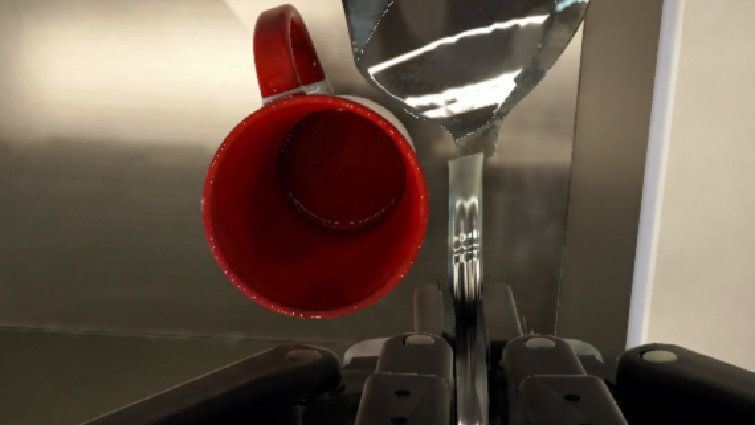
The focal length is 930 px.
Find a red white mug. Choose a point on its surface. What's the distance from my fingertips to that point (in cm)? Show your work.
Where the fingertips would meet: pixel (465, 329), depth ≈ 20.0 cm
Red white mug: pixel (280, 236), depth ≈ 42.4 cm
Ahead = object depth - fingertip depth = 42.4 - 20.0 = 22.4 cm
Right of the fingertips ≈ -7.5 cm
Down from the fingertips ≈ -1.7 cm
Total distance = √(ahead² + right² + down²) = √(22.4² + (-7.5)² + (-1.7)²) = 23.7 cm
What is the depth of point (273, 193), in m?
0.448
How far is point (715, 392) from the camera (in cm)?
13.6
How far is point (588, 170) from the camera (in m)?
0.428
